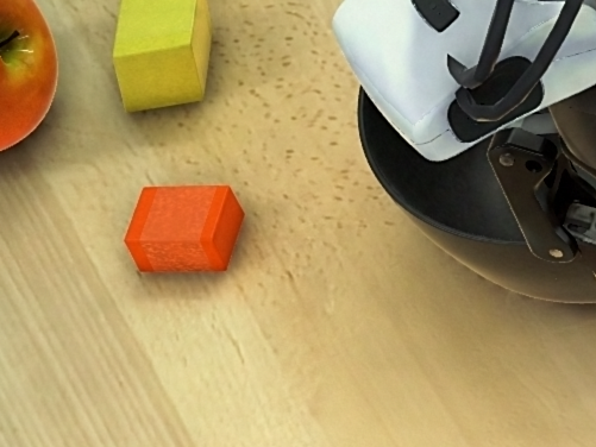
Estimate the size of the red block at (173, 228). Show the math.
Physical size ~ 4.2 cm
Edge pixels: (128, 228), (240, 228)
Apparent size = 240 - 128 = 112 px
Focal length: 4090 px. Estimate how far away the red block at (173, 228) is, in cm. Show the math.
Depth = focal length * physical size / apparent size = 4090 * 4.2 / 112 = 153.4 cm
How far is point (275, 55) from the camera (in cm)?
162.1
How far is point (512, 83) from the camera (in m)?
1.222
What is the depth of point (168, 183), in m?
1.594
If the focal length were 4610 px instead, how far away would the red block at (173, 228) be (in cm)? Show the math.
Depth = focal length * physical size / apparent size = 4610 * 4.2 / 112 = 172.9 cm
